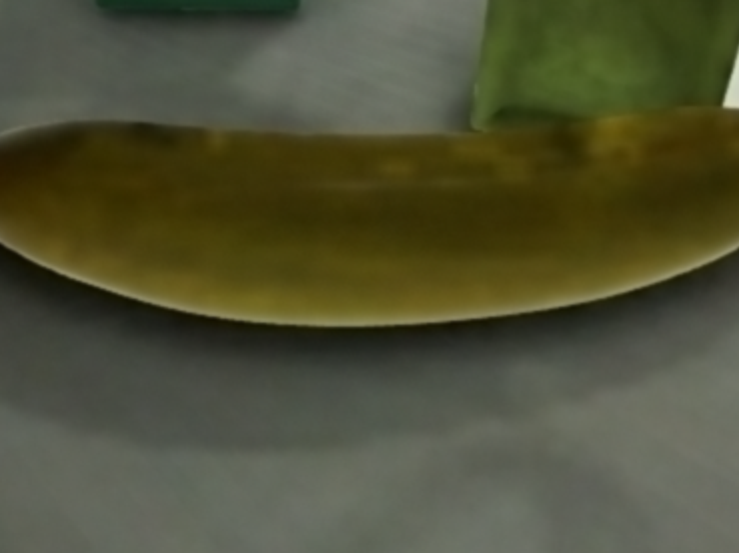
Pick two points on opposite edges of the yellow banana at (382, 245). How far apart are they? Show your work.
Actual size ≈ 3.5 cm
Edge pixels: (381, 134), (384, 324)
Apparent size = √((384 - 381)² + (324 - 134)²) = 190 px
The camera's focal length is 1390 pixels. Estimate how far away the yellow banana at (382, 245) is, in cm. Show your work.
Depth = focal length · actual size / apparent size = 1390 · 3.5 / 190 = 25.6 cm
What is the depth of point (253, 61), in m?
0.345
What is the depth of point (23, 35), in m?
0.350
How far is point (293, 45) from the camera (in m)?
0.353
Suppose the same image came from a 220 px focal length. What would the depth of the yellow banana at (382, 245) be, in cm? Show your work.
Depth = focal length · actual size / apparent size = 220 · 3.5 / 190 = 4.1 cm
